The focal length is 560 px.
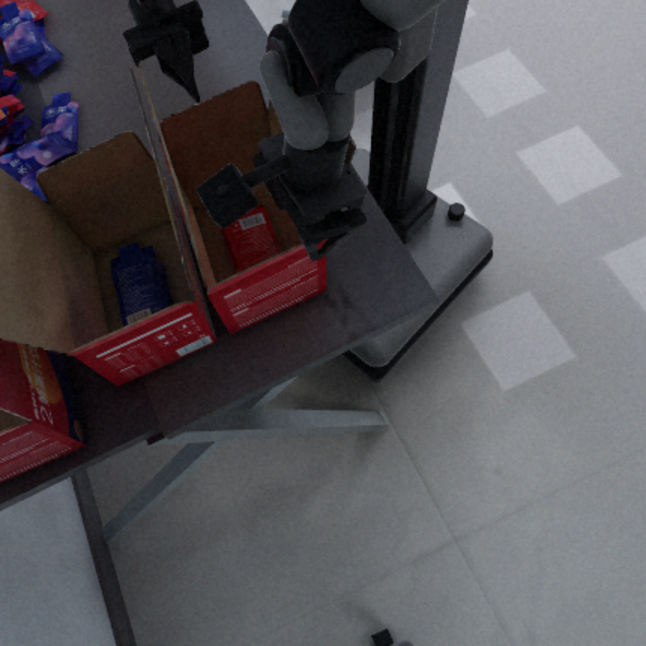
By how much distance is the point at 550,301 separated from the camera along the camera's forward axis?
1.58 metres

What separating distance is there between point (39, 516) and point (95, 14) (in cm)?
100.4

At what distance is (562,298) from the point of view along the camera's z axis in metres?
1.58

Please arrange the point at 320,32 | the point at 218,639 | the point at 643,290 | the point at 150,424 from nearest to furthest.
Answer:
the point at 320,32, the point at 150,424, the point at 218,639, the point at 643,290

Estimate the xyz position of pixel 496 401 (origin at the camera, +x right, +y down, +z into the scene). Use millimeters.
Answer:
(438, 201, 1478)

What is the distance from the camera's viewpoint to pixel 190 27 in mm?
710

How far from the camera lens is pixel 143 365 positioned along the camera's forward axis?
0.71 m

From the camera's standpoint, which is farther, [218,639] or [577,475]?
[577,475]

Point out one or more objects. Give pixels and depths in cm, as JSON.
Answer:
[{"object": "open cardboard box", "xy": [108, 206], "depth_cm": 74.2}]

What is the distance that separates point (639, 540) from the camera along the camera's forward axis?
4.425 ft

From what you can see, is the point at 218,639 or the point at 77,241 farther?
the point at 218,639

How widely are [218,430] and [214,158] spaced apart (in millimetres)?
390

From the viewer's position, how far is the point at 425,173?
129.1 centimetres

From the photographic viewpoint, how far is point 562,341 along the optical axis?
1.53 meters

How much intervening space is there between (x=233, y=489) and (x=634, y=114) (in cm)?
163.6

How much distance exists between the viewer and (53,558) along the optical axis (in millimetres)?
1104

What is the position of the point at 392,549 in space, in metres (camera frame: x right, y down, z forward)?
(0.161, 0.536, 1.351)

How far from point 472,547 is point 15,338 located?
1166 mm
